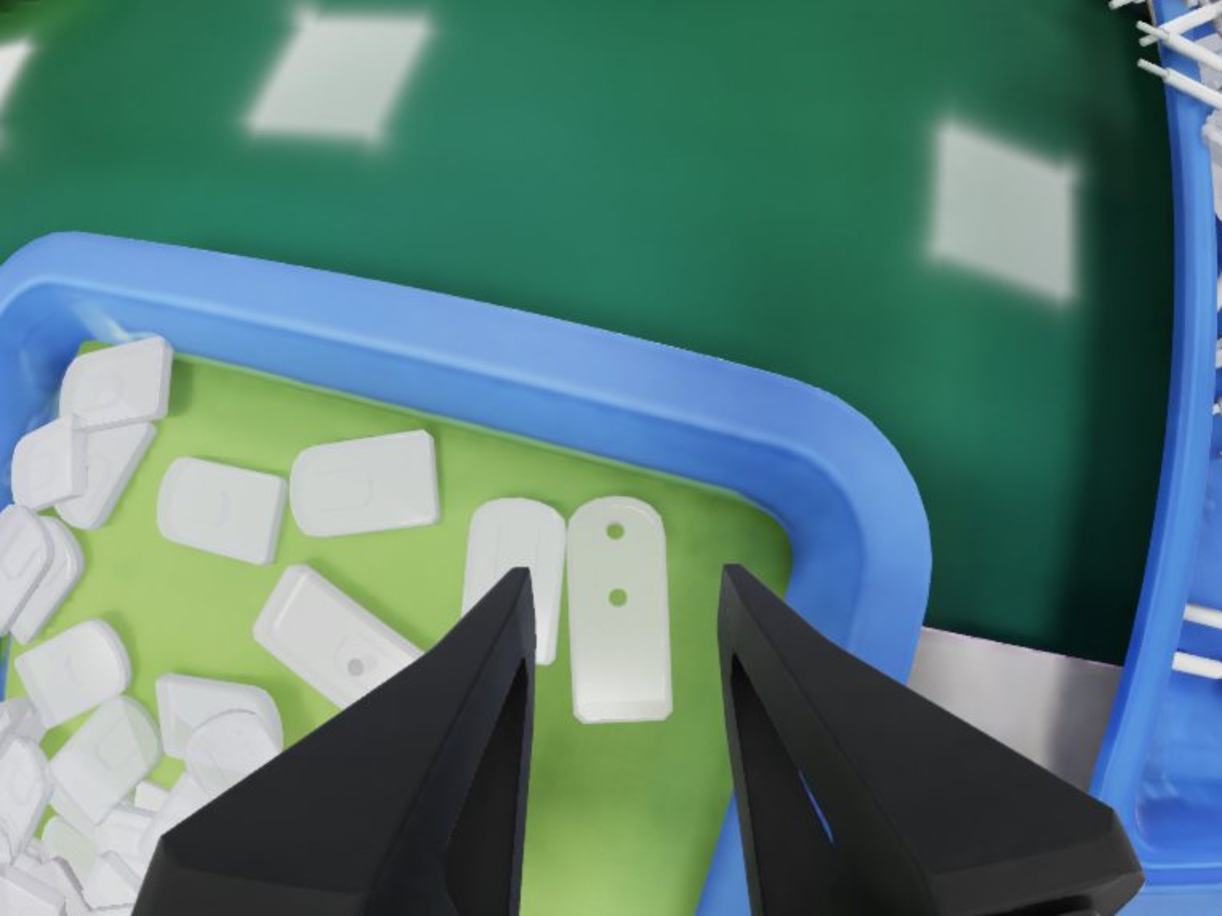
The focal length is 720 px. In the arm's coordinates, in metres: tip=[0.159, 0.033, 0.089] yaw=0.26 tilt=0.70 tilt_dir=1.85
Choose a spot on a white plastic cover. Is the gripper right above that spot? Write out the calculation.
White plastic cover: at (615, 660)
Where the gripper would land: (625, 593)
Gap right in the picture: about -0.003 m
Gap up in the picture: about -0.014 m
Picture right, in the arm's axes = (cos(yaw), sin(yaw)) = (cos(0.26), sin(0.26)) = (0.966, 0.257)
Picture up, in the arm's axes = (-sin(yaw), cos(yaw)) = (-0.257, 0.966)
Move = gap right * picture right + gap up * picture up = -0.003 * (0.966, 0.257) + (-0.014) * (-0.257, 0.966) = (0.001, -0.014) m
Goal = tip + move = (0.159, 0.033) + (0.001, -0.014) = (0.160, 0.019) m
Distance to move = sqrt(0.001^2 + (-0.014)^2) = 0.014 m
Lined up (within 0.02 m)? 0.014 < 0.02, so yes
